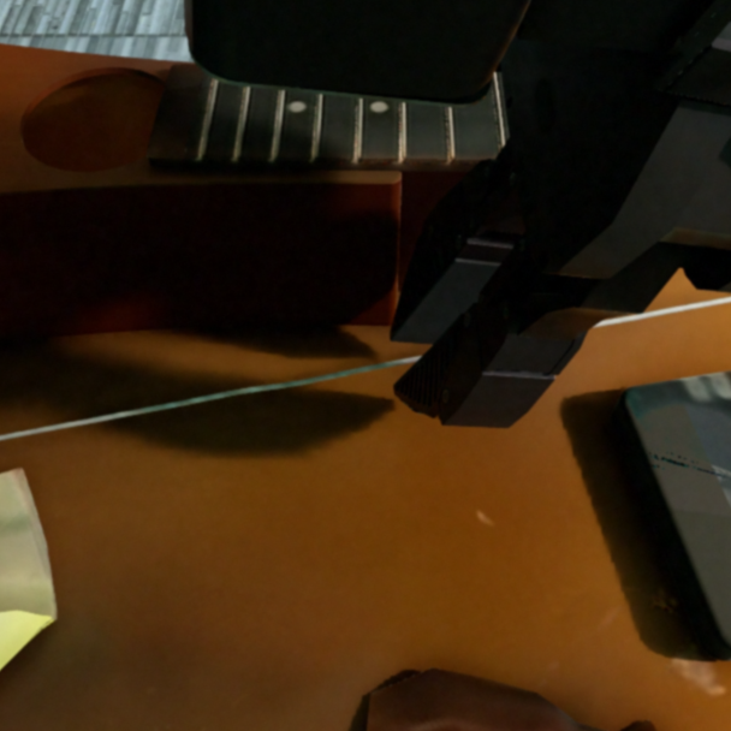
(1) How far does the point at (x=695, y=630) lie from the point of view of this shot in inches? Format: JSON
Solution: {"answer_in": 11}
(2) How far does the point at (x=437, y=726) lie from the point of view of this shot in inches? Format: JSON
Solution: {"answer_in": 10}
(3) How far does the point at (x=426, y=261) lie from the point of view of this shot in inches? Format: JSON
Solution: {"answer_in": 11}
